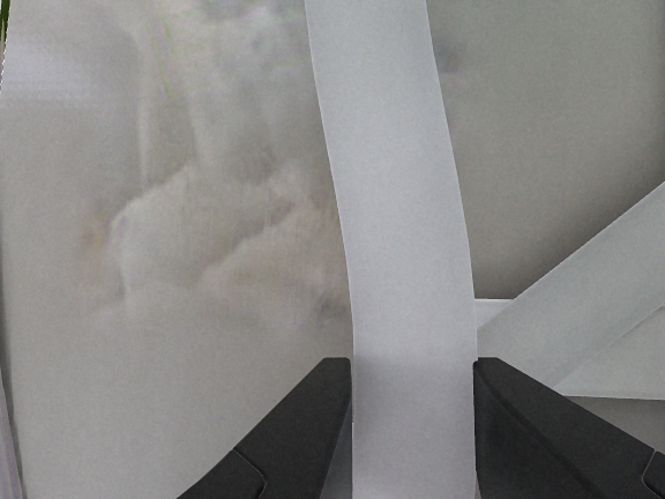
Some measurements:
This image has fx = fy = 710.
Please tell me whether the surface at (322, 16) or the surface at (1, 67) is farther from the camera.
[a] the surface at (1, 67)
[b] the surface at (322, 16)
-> [a] the surface at (1, 67)
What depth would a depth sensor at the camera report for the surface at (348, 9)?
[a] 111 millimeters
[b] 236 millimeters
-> [a] 111 millimeters
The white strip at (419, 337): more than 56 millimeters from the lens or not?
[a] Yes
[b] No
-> [a] Yes
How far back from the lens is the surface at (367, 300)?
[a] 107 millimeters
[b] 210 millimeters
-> [a] 107 millimeters
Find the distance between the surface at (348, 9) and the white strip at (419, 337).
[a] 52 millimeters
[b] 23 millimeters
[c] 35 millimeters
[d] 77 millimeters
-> [a] 52 millimeters
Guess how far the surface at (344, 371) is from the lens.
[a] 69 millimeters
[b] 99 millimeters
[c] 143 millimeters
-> [b] 99 millimeters
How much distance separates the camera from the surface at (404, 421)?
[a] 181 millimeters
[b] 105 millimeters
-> [b] 105 millimeters
